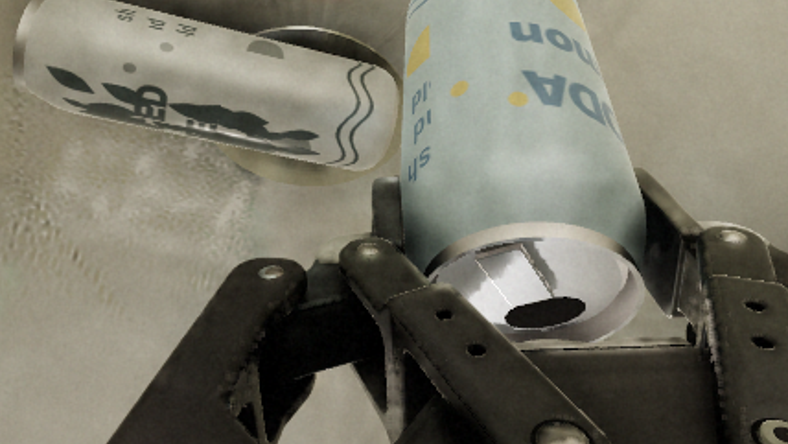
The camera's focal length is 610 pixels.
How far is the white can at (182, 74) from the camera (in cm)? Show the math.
True span ≈ 15.5 cm
Edges: (15, 40), (395, 119)
Span in pixels = √((395 − 15)² + (119 − 40)²) = 388 px
Depth = focal length × true span / span in pixels = 610 × 15.5 / 388 = 24.4 cm
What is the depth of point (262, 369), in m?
0.116
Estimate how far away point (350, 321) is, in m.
0.117
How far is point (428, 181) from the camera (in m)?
0.139
